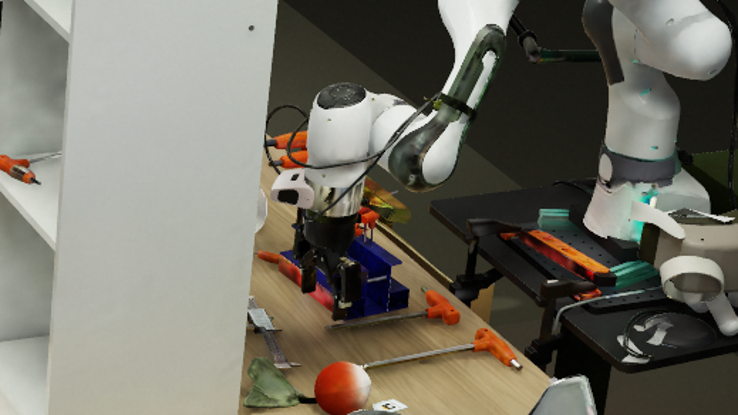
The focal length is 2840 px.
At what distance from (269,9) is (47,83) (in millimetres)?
410

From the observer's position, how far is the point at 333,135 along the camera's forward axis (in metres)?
3.992

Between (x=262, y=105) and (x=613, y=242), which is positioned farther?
(x=613, y=242)

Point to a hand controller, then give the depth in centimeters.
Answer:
(691,262), 421.7 centimeters

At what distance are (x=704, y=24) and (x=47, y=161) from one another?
101.4 centimetres

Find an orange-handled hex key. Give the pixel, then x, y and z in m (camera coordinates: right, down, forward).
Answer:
[492,346], at (0.189, 0.212, 4.334)

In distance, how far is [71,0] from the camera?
12.494 feet

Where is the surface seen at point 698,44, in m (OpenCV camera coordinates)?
(0.498, -0.246, 4.279)

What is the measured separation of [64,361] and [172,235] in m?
0.228

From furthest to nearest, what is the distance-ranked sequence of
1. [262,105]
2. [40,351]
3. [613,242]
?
[613,242] → [40,351] → [262,105]

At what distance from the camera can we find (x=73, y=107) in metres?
3.728

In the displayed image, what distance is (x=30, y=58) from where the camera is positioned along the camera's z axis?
4013mm

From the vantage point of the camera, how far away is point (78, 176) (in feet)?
12.389

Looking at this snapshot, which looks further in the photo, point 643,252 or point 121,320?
point 643,252

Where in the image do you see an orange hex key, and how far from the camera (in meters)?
[441, 303], 4.442 meters

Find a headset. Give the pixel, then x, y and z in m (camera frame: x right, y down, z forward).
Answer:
(664, 239), at (0.446, 0.048, 4.283)

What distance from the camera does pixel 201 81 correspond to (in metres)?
3.805

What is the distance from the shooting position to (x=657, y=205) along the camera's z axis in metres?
4.437

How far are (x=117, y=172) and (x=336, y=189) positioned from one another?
0.369 metres

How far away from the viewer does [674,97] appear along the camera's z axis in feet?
14.492

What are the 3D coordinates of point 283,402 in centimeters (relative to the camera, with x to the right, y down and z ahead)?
(-12.4, 28.4, 411.8)
